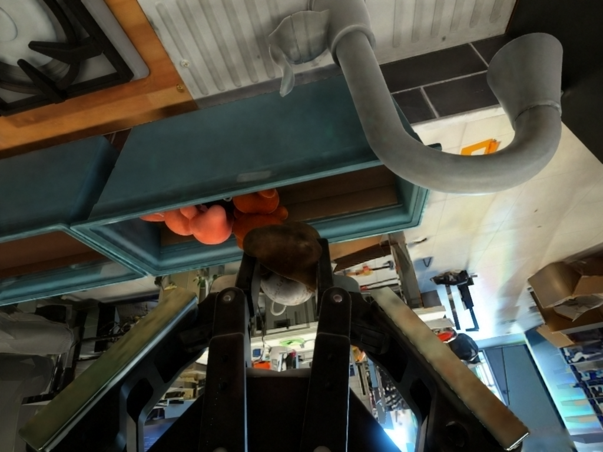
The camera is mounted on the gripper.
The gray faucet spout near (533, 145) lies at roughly one hundred forty-one millimetres from the camera.
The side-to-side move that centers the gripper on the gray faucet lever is six millimetres right.
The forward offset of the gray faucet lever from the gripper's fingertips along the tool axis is one hundred thirty-eight millimetres.
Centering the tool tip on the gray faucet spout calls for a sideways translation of one hundred sixteen millimetres right.
